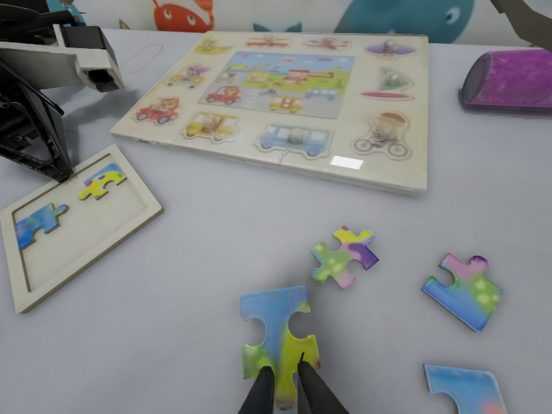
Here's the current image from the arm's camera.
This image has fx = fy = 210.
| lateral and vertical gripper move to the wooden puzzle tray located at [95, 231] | Left: 14.3 cm, up: 4.2 cm. |
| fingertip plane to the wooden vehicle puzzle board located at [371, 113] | 9.8 cm. |
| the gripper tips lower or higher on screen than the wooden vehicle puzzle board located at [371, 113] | Lower. |
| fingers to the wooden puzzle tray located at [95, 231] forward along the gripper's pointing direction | 8.5 cm. |
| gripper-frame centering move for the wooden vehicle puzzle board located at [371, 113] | Right: 7.5 cm, up: 13.8 cm. |
